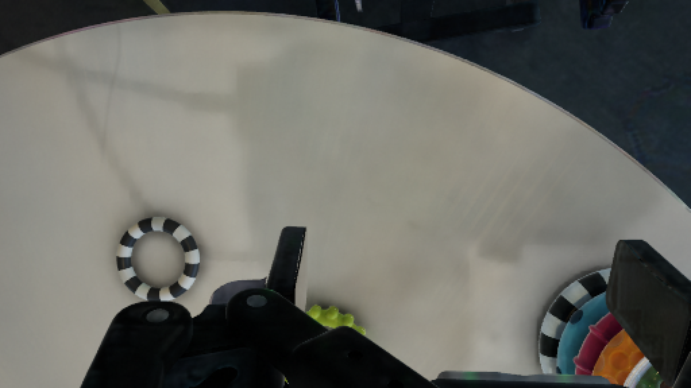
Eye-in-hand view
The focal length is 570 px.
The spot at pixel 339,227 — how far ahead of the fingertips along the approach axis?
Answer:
20.7 cm.
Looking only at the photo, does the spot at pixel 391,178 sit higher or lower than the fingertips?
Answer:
Higher.
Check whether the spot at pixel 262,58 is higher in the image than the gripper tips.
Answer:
Yes.
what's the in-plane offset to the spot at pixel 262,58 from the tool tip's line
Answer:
9.3 cm to the left / 2.3 cm up.
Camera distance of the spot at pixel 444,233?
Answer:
39.1 cm.
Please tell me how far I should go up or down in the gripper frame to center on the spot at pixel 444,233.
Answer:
8.9 cm down.
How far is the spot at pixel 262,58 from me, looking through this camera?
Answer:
39.9 cm.
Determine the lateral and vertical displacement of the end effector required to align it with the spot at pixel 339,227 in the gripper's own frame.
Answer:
3.9 cm to the left / 8.8 cm down.
